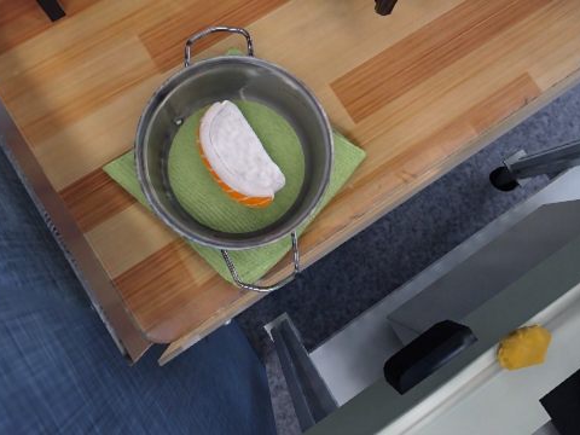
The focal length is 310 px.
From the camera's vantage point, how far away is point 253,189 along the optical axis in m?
0.146

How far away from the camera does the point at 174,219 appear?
0.473ft

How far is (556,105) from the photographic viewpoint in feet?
2.804

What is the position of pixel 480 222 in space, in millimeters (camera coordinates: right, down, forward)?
(446, 13, 793)

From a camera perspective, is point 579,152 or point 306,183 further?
point 579,152

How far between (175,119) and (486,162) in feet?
2.755

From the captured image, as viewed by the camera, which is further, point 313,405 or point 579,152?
point 579,152

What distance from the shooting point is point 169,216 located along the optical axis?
14.3 cm

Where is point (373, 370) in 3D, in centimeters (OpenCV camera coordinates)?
(13.3, 25.1, 52.6)

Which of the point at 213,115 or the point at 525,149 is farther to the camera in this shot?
the point at 525,149

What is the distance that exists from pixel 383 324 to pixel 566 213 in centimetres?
32.1

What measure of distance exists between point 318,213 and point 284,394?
0.637 meters

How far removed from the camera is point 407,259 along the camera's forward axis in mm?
757

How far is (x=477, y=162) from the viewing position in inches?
31.80

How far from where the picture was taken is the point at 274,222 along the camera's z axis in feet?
0.578

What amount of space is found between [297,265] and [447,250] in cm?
72.4

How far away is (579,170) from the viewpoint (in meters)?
0.618
